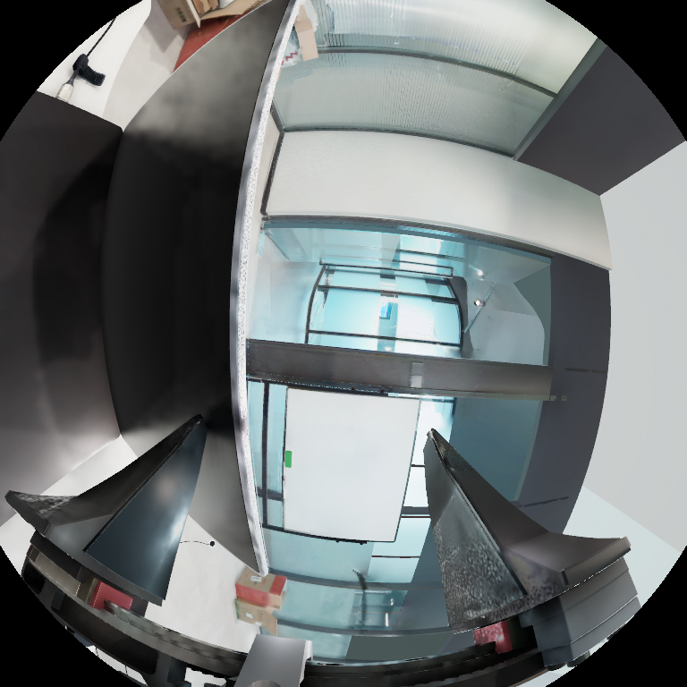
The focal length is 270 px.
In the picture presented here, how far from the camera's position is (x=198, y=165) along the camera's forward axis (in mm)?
84

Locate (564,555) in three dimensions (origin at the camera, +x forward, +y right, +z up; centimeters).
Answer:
(3.2, 4.7, -4.5)

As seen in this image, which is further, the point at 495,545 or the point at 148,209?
the point at 148,209

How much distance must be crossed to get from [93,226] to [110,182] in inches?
1.82

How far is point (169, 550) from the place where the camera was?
0.207 ft

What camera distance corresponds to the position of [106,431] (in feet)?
0.637

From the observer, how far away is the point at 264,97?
6.5 cm

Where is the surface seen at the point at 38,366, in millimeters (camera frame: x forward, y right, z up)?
(118, -239, -18)

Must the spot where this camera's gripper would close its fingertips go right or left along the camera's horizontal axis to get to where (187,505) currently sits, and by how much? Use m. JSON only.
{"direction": "left", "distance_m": 0.046}

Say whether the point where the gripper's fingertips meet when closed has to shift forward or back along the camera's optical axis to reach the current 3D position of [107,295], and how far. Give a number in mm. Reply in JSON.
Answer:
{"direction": "forward", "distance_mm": 64}

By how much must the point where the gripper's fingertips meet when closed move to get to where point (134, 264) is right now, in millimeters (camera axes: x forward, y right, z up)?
(22, -111, 83)

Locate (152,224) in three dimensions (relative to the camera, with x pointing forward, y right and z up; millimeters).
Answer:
(108, -98, 61)

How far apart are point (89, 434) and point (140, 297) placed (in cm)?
17.8

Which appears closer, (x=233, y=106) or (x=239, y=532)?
(x=233, y=106)

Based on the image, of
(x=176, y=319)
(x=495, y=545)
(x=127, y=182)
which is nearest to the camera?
(x=495, y=545)

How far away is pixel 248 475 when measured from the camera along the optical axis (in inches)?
3.81

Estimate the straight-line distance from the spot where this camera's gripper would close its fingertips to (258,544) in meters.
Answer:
0.071

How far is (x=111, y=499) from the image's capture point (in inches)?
1.90

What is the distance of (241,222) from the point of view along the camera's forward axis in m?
0.075

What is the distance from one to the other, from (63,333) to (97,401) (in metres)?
0.077

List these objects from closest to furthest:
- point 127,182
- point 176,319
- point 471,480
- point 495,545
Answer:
1. point 495,545
2. point 471,480
3. point 176,319
4. point 127,182

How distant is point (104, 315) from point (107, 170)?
139 mm

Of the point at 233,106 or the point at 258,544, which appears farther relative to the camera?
the point at 258,544

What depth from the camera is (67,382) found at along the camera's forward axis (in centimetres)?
15.0

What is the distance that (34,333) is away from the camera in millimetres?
113

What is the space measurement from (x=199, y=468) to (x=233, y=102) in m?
0.145

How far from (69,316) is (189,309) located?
18.1 centimetres
